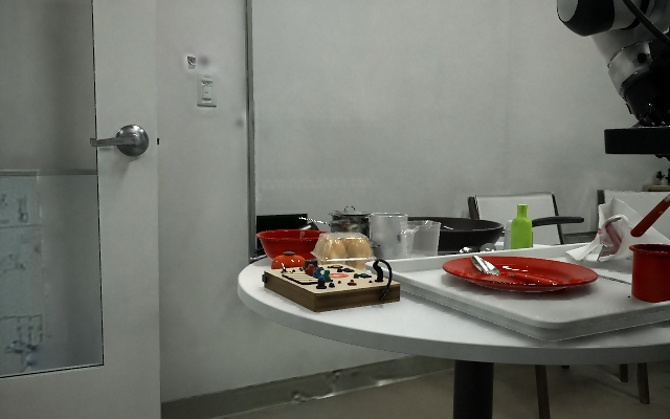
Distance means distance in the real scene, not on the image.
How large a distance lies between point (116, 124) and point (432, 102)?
1.316 metres

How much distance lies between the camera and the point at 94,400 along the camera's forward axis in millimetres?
1772

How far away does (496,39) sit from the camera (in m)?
2.659

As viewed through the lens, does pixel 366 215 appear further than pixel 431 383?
No

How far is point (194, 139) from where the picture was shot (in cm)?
207.2

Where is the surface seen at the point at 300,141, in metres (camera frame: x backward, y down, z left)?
(-2.247, -0.251, 0.127)

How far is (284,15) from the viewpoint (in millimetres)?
2175

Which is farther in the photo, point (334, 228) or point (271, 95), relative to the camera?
point (271, 95)

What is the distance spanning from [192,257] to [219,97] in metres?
0.562

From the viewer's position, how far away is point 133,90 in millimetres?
1747

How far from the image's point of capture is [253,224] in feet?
7.120

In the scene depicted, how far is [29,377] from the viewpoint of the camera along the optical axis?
1693 mm

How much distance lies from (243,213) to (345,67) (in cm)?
68.3

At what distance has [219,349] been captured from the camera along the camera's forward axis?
2.176 meters

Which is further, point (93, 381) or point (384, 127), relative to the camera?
point (384, 127)

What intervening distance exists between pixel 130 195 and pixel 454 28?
5.023 feet

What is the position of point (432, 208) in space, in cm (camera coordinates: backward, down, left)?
(-256.6, -0.2, -41.6)
